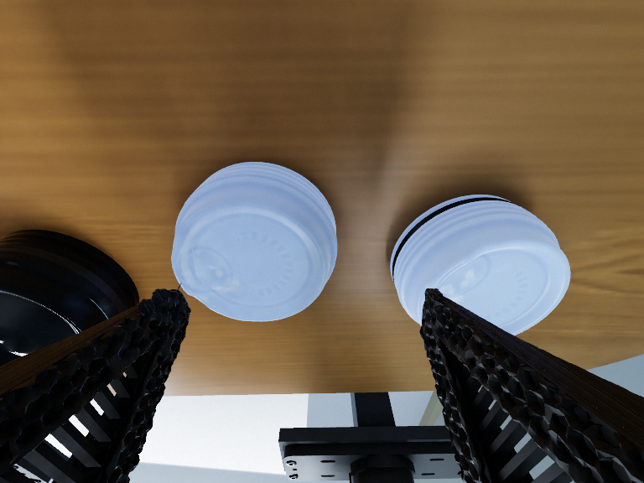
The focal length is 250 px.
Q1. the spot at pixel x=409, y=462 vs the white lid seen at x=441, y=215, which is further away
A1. I'd go with the spot at pixel x=409, y=462.

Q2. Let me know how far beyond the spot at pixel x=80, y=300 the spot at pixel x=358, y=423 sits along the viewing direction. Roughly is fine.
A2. The spot at pixel x=358, y=423 sits 15 centimeters further back.

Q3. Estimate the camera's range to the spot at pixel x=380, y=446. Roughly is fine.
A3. Close to 25 centimeters.

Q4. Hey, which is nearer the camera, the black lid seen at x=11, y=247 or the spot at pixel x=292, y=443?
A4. The black lid seen at x=11, y=247 is nearer the lens.

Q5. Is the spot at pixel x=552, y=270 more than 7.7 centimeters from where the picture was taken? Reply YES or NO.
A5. YES

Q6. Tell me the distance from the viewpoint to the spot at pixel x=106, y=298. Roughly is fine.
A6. Depth: 14 centimeters.

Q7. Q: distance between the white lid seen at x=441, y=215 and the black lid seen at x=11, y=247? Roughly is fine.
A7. They're about 22 centimeters apart.

